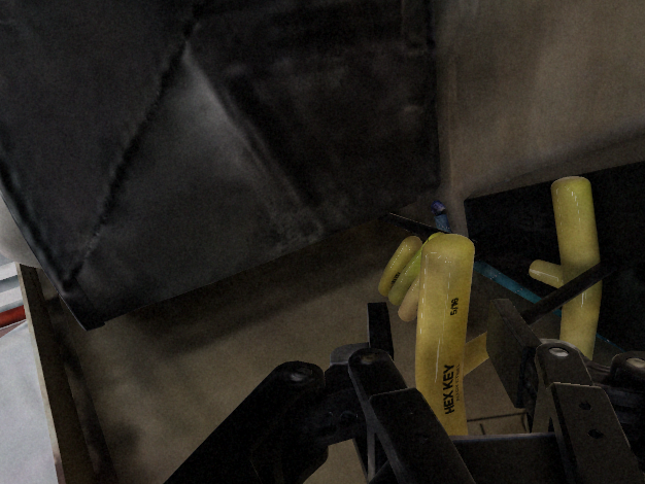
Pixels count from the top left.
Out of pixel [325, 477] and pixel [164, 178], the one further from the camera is pixel [164, 178].
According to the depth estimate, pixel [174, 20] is 30.2 cm from the camera.
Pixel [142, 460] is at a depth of 27.6 cm.
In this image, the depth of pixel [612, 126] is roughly 27.7 cm.
